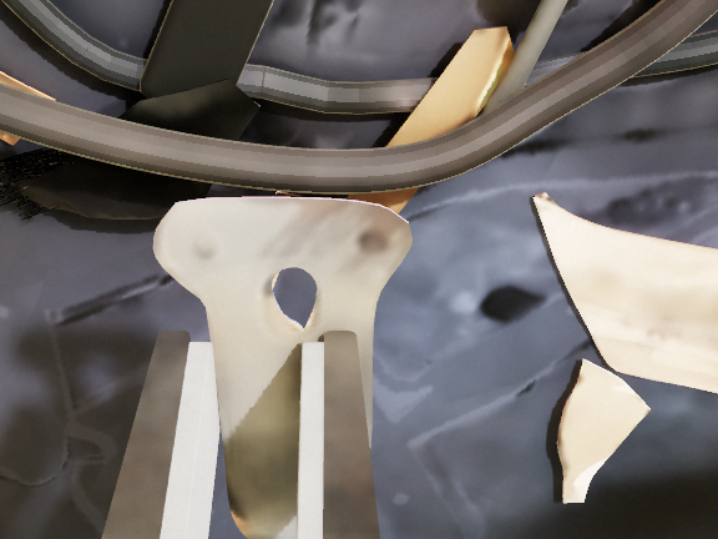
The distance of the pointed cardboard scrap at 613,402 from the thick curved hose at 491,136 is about 3.4 in.
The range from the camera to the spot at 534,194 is 9.2 in.
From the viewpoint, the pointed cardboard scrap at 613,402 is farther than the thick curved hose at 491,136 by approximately 2.3 in.
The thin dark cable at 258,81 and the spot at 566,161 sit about 2.6 in from each other.
